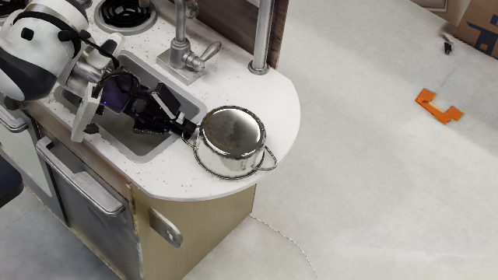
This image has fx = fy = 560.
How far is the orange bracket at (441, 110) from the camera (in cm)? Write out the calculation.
Actual size ≈ 15.4 cm
Opposite edges: (417, 95), (457, 120)
Size in pixels = √((457 - 417)² + (120 - 95)²) = 47 px
Depth = focal length × actual size / size in pixels = 560 × 15.4 / 47 = 183.5 cm
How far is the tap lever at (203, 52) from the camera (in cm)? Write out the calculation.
Actual size ≈ 7.1 cm
Opposite edges: (190, 67), (214, 42)
Size in pixels = √((214 - 190)² + (67 - 42)²) = 35 px
Depth = focal length × actual size / size in pixels = 560 × 7.1 / 35 = 113.6 cm
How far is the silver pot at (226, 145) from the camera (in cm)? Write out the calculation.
Actual size ≈ 13.4 cm
Opposite edges: (194, 156), (266, 130)
Size in pixels = √((266 - 194)² + (156 - 130)²) = 77 px
Depth = focal length × actual size / size in pixels = 560 × 13.4 / 77 = 97.5 cm
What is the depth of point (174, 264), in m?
1.355
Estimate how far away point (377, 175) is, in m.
1.726
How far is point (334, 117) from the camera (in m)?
1.859
